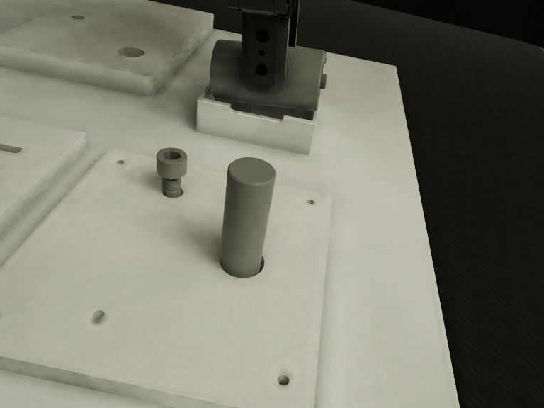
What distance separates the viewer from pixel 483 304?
18.6 centimetres

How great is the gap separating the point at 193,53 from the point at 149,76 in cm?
8.5

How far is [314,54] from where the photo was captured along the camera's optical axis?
0.230 meters

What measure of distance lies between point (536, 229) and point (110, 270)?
216 millimetres

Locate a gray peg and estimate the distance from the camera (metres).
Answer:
(241, 232), 0.148 metres

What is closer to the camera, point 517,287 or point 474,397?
point 474,397

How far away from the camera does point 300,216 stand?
19.3cm

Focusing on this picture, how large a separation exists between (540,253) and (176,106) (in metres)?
0.219

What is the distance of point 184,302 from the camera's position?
0.149 m

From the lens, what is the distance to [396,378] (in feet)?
0.478

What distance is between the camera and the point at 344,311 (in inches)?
6.49

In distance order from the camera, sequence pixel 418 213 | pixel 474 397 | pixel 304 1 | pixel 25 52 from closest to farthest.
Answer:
pixel 474 397, pixel 418 213, pixel 25 52, pixel 304 1

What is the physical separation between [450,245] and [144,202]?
0.146 m

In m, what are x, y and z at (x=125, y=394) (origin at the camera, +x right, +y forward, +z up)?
(-0.042, 0.129, -0.055)

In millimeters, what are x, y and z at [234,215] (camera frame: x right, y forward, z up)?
(-12, 145, -4)

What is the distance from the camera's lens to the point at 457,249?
0.698 ft

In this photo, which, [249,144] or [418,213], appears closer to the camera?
[418,213]

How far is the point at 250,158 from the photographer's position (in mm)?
146
